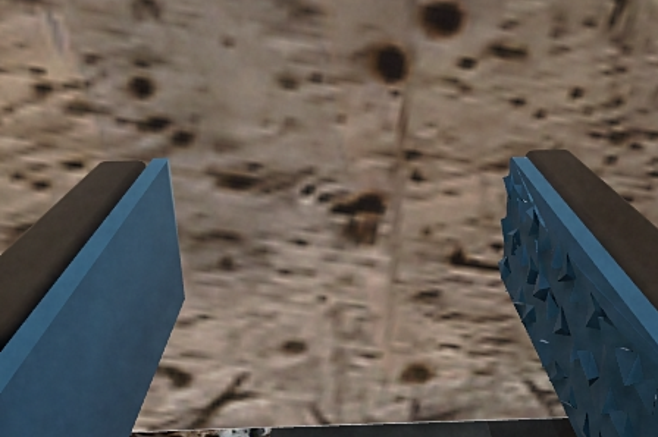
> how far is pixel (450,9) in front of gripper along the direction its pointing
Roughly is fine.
0.08 m
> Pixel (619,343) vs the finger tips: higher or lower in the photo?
lower
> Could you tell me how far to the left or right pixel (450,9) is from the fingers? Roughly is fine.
right: 0.03 m
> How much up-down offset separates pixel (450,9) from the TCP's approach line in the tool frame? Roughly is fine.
up: 0.02 m
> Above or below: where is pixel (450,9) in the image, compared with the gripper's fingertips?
above
